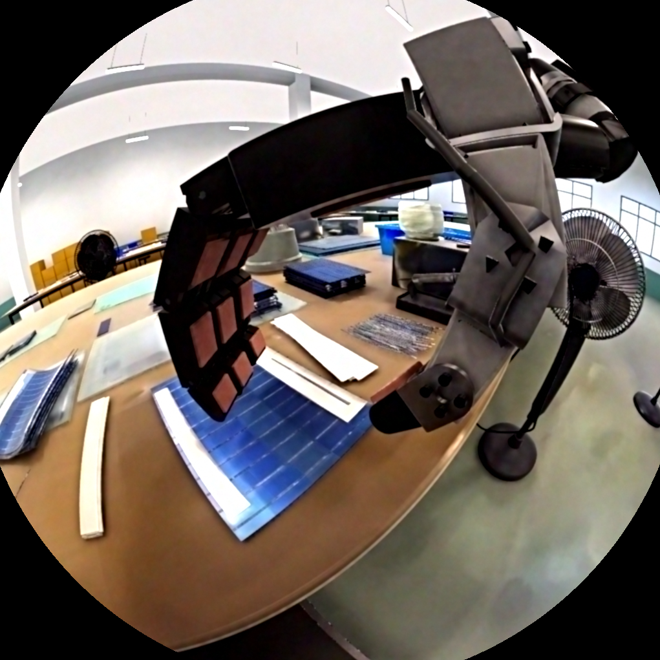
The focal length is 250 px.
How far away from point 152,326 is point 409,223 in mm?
513

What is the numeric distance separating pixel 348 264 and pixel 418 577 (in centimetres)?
101.9

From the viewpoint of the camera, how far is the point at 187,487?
13.7cm

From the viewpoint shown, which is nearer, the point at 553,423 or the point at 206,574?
the point at 206,574

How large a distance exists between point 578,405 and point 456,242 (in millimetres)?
1517

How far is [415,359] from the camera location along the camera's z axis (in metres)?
0.273

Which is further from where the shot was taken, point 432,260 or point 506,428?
point 506,428

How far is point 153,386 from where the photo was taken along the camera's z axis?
9.35 inches

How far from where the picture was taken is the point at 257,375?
25.5 cm

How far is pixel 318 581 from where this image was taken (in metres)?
0.087

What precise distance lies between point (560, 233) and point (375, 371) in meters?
0.233

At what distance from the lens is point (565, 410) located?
0.912 m

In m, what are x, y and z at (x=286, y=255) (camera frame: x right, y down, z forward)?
(-0.116, -0.197, 0.624)

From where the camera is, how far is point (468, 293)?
0.172 ft

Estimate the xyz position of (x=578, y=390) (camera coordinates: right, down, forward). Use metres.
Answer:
(1.678, 0.406, 1.011)

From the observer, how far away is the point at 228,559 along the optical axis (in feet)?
0.308

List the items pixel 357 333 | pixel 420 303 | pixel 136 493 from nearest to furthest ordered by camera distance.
pixel 136 493
pixel 357 333
pixel 420 303
